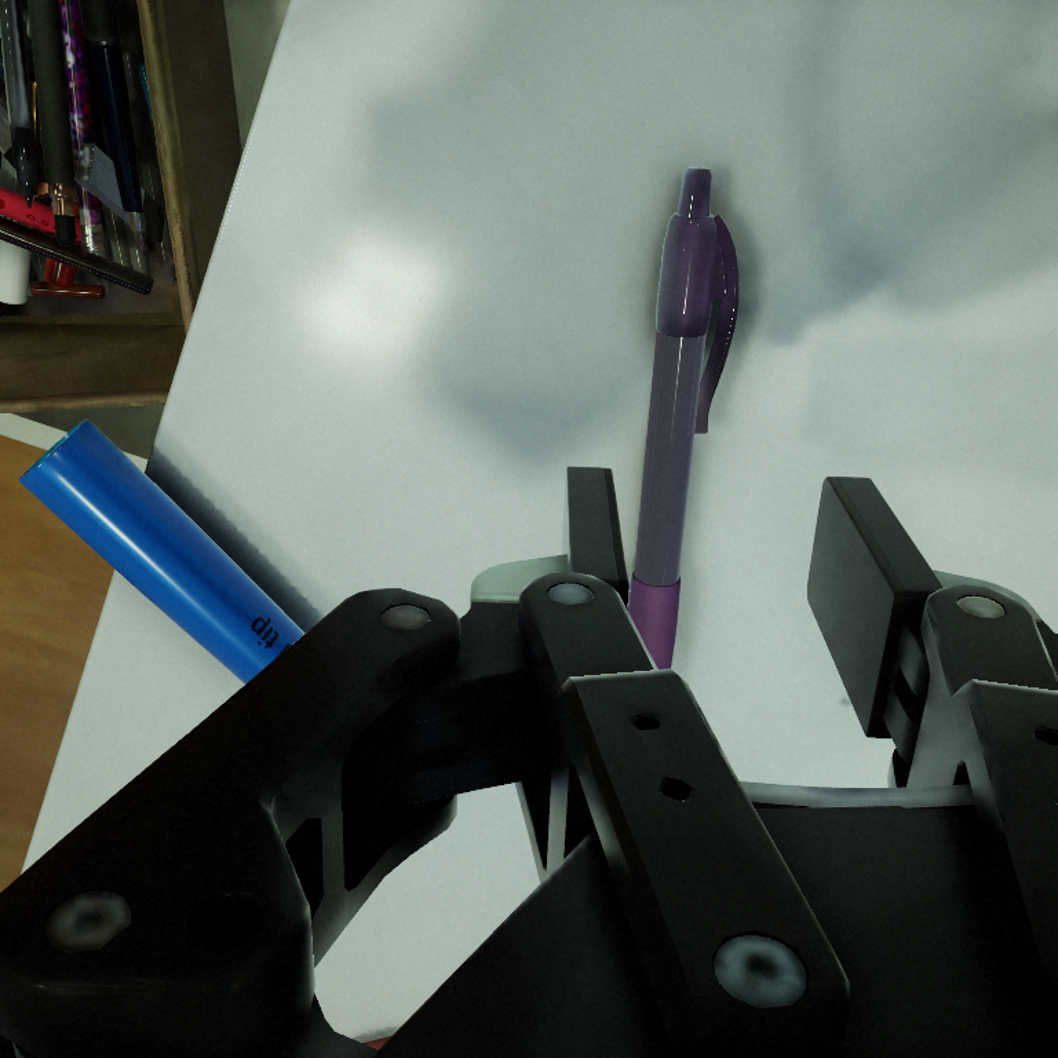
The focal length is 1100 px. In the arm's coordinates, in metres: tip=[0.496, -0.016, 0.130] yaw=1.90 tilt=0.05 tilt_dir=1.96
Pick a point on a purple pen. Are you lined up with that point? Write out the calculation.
Purple pen: pixel (679, 412)
Spot straight below the gripper: (642, 383)
Error right in the image ≈ 0.006 m
Error up in the image ≈ -0.003 m
Image right, in the arm's axes = (cos(yaw), sin(yaw)) = (cos(1.90), sin(1.90)) = (-0.323, 0.946)
Image up, in the arm's axes = (-sin(yaw), cos(yaw)) = (-0.946, -0.323)
Move = error right * image right + error up * image up = 0.006 * (-0.323, 0.946) + (-0.003) * (-0.946, -0.323) = (0.001, 0.007) m
Goal = tip + move = (0.496, -0.016) + (0.001, 0.007) = (0.497, -0.009) m
Length of the move = sqrt(0.001^2 + 0.007^2) = 0.007 m
Lined up (within 0.02 m)? 0.007 < 0.02, so yes
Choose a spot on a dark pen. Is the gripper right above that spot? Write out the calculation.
Dark pen: pixel (36, 244)
Spot straight below the gripper: (642, 383)
Error right in the image ≈ -0.213 m
Error up in the image ≈ -0.021 m (as if seen from straight overhead; perspective puts the point's pixel above the landing spot)
Image right, in the arm's axes = (cos(yaw), sin(yaw)) = (cos(1.90), sin(1.90)) = (-0.323, 0.946)
Image up, in the arm's axes = (-sin(yaw), cos(yaw)) = (-0.946, -0.323)
Move = error right * image right + error up * image up = -0.213 * (-0.323, 0.946) + (-0.021) * (-0.946, -0.323) = (0.089, -0.195) m
Goal = tip + move = (0.496, -0.016) + (0.089, -0.195) = (0.585, -0.211) m
Length of the move = sqrt(0.089^2 + (-0.195)^2) = 0.214 m
Lined up (within 0.02 m)? 0.214 >= 0.02, so no
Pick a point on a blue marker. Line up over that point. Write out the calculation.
Blue marker: pixel (156, 543)
Spot straight below the gripper: (642, 383)
Error right in the image ≈ -0.102 m
Error up in the image ≈ -0.031 m
Image right, in the arm's axes = (cos(yaw), sin(yaw)) = (cos(1.90), sin(1.90)) = (-0.323, 0.946)
Image up, in the arm's axes = (-sin(yaw), cos(yaw)) = (-0.946, -0.323)
Move = error right * image right + error up * image up = -0.102 * (-0.323, 0.946) + (-0.031) * (-0.946, -0.323) = (0.062, -0.086) m
Goal = tip + move = (0.496, -0.016) + (0.062, -0.086) = (0.558, -0.102) m
Length of the move = sqrt(0.062^2 + (-0.086)^2) = 0.106 m
Lined up already (within 0.02 m)? 0.106 >= 0.02, so no
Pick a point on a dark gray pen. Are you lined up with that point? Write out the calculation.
Dark gray pen: pixel (64, 177)
Spot straight below the gripper: (642, 383)
Error right in the image ≈ -0.193 m
Error up in the image ≈ 0.008 m
Image right, in the arm's axes = (cos(yaw), sin(yaw)) = (cos(1.90), sin(1.90)) = (-0.323, 0.946)
Image up, in the arm's axes = (-sin(yaw), cos(yaw)) = (-0.946, -0.323)
Move = error right * image right + error up * image up = -0.193 * (-0.323, 0.946) + 0.008 * (-0.946, -0.323) = (0.055, -0.185) m
Goal = tip + move = (0.496, -0.016) + (0.055, -0.185) = (0.551, -0.201) m
Length of the move = sqrt(0.055^2 + (-0.185)^2) = 0.193 m
Lined up (within 0.02 m)? 0.193 >= 0.02, so no
